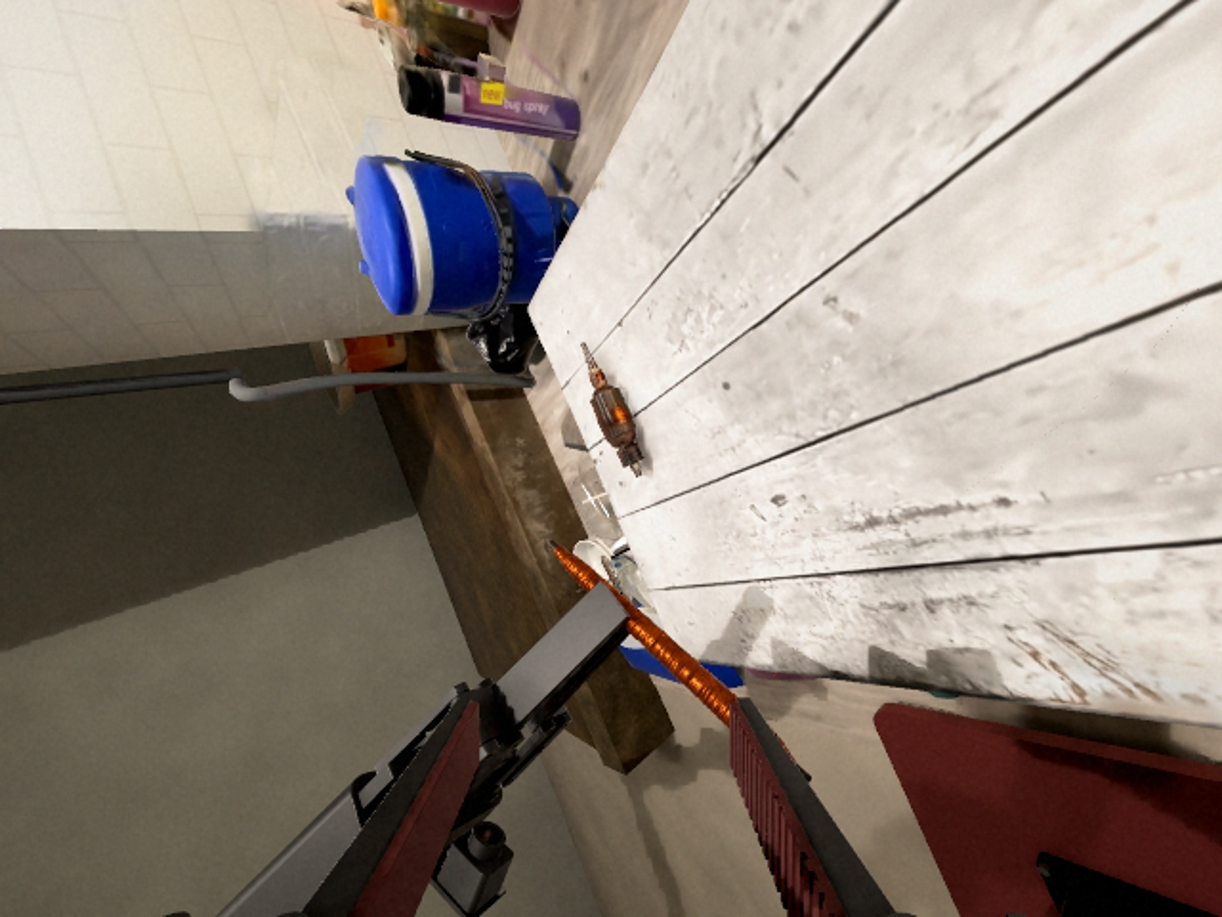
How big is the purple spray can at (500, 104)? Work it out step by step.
Physical size ≈ 24.1 cm
Edge pixels: (443, 95), (580, 118)
Size in pixels = √((580 - 443)² + (118 - 95)²) = 139 px
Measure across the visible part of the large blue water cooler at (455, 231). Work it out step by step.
Physical size ≈ 28.2 cm
Edge pixels: (439, 316), (468, 166)
Size in pixels = √((468 - 439)² + (316 - 166)²) = 153 px
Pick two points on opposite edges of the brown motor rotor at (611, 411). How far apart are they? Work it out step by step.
Physical size ≈ 15.0 cm
Edge pixels: (584, 342), (638, 477)
Size in pixels = √((638 - 584)² + (477 - 342)²) = 145 px
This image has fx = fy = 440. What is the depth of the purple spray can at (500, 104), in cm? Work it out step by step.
Distance = focal length × physical size / size in pixels = 440 × 24.1 / 139 = 76.3 cm
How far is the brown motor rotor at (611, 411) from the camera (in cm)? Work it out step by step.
Distance = focal length × physical size / size in pixels = 440 × 15.0 / 145 = 45.5 cm
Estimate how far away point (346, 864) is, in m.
0.089
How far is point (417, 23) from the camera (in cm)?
87.3
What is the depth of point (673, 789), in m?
1.284
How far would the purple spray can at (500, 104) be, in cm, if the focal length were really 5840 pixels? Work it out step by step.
Distance = focal length × physical size / size in pixels = 5840 × 24.1 / 139 = 1012.5 cm
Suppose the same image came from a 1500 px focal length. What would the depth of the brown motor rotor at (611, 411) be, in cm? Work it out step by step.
Distance = focal length × physical size / size in pixels = 1500 × 15.0 / 145 = 155.2 cm
